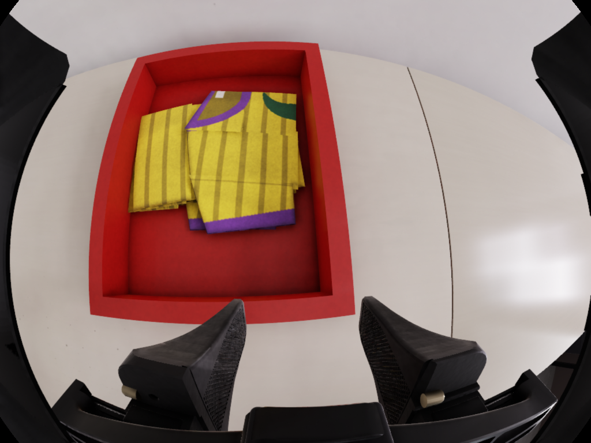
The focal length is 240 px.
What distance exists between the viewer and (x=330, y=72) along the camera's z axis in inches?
14.42

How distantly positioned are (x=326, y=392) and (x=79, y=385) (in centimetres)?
28.9

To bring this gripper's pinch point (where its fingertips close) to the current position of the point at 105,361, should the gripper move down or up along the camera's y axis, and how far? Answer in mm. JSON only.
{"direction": "down", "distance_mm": 149}

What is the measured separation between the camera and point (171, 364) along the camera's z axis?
5.1 centimetres

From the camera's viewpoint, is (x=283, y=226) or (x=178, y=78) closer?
(x=283, y=226)

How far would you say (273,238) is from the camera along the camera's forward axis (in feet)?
0.948

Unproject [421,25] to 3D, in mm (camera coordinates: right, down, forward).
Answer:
(222, -348, 292)

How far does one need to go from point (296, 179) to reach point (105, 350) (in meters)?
0.355

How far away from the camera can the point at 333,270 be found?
0.758ft

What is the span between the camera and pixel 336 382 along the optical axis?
26.1 centimetres

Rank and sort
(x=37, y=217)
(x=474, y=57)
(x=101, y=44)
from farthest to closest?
(x=474, y=57)
(x=101, y=44)
(x=37, y=217)

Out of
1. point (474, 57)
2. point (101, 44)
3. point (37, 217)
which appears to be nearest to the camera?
point (37, 217)

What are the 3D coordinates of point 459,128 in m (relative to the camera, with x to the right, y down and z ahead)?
(0.318, -0.180, 0.377)

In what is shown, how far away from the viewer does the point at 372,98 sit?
36.3 centimetres

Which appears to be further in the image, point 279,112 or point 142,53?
point 142,53

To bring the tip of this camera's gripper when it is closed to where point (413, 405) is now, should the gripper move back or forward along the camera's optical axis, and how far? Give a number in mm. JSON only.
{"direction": "back", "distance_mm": 69}

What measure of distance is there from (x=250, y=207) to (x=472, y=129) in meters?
0.463

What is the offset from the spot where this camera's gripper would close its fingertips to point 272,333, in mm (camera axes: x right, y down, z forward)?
(-31, 86, 148)

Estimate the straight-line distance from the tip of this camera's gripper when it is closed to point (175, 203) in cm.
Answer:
22.3

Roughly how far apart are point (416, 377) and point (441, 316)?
1.031 feet

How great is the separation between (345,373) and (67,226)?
455 mm

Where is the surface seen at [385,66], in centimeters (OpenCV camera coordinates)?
(17.6, -30.3, 38.9)

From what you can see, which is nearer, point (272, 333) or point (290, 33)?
point (272, 333)

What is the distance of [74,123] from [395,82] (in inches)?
24.05

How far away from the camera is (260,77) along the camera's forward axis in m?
0.343

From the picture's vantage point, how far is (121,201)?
252 millimetres

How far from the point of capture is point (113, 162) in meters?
0.230
